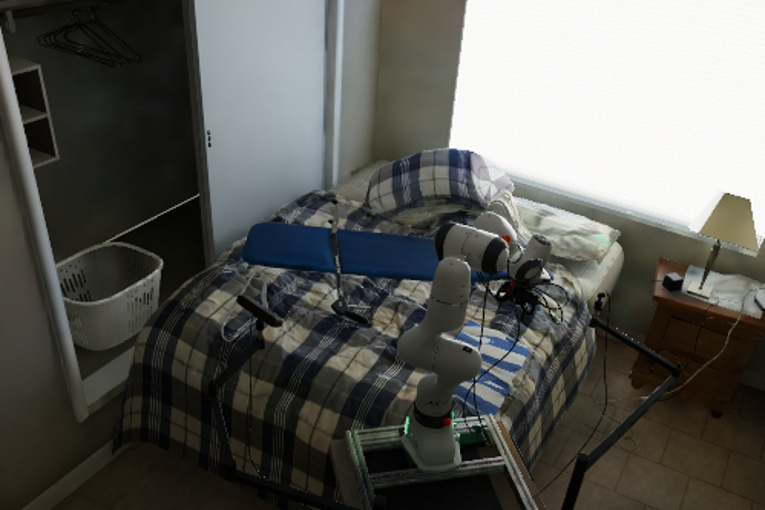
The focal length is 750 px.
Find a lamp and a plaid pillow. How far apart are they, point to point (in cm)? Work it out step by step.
Lamp: at (725, 210), depth ≈ 339.4 cm
Plaid pillow: at (448, 170), depth ≈ 362.0 cm
Gap in the image plane ≈ 127.6 cm
Depth gap = 362.0 - 339.4 = 22.6 cm
Distance = √(gap in the image plane² + depth gap²) = √(127.6² + 22.6²) = 129.6 cm
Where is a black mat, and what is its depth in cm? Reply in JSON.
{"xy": [425, 496], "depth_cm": 226.8}
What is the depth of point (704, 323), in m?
3.655
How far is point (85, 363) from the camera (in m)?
3.156
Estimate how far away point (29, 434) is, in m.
2.746
